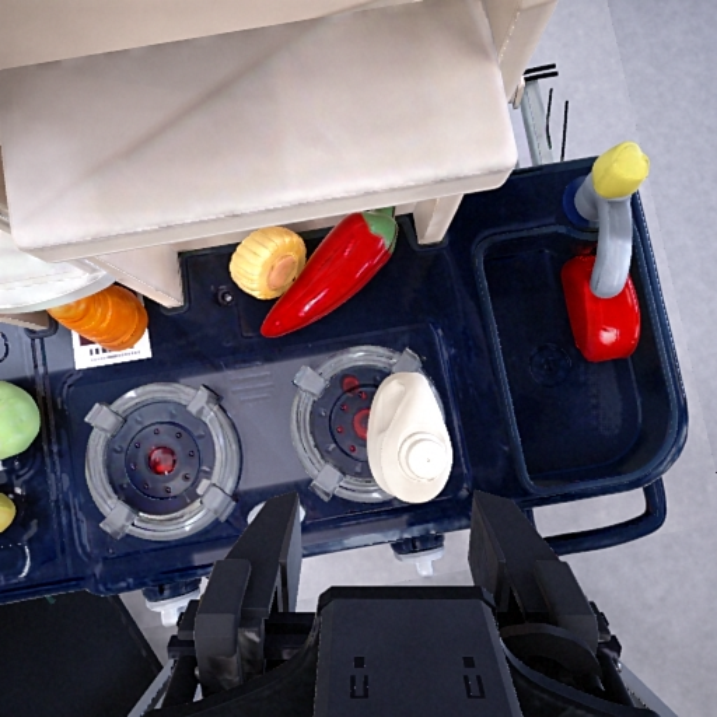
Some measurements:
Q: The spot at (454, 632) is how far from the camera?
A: 0.084 meters
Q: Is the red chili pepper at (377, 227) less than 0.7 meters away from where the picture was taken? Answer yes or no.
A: Yes
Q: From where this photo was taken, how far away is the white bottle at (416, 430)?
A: 0.199 meters
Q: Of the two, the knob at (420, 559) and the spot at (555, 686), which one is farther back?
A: The knob at (420, 559)
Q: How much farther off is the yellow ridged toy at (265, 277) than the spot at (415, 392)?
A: 0.061 meters
